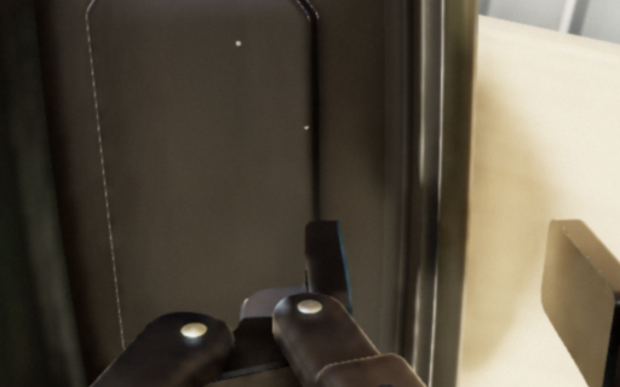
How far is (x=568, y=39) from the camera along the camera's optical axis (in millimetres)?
186

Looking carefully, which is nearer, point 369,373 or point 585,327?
point 369,373

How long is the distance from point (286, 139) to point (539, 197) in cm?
6.6

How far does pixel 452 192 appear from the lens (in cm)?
15.2

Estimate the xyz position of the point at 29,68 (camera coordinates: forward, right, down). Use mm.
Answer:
(221, -81, -36)

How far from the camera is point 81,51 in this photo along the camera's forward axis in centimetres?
21.4

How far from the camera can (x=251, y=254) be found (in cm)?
21.7

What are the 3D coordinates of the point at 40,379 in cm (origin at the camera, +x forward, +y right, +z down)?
(24.6, -8.8, 6.0)

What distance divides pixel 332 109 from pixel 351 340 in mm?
96

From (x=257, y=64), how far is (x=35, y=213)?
0.089 metres

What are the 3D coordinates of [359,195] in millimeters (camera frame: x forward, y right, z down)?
(205, 13, 0)

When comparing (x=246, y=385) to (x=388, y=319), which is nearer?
(x=246, y=385)

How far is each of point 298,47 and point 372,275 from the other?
2.56 inches

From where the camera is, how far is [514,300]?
204mm

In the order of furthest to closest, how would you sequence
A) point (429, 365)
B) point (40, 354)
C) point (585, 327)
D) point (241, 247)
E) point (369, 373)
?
1. point (40, 354)
2. point (241, 247)
3. point (429, 365)
4. point (585, 327)
5. point (369, 373)

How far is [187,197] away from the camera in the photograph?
217 millimetres

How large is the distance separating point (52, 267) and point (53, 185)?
0.028 metres

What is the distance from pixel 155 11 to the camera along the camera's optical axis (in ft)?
0.659

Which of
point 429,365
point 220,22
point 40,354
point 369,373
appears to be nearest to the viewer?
point 369,373

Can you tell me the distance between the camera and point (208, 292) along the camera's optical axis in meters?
0.226

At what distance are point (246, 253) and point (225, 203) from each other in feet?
0.051

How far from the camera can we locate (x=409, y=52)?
7.26 inches

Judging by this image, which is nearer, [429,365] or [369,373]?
[369,373]
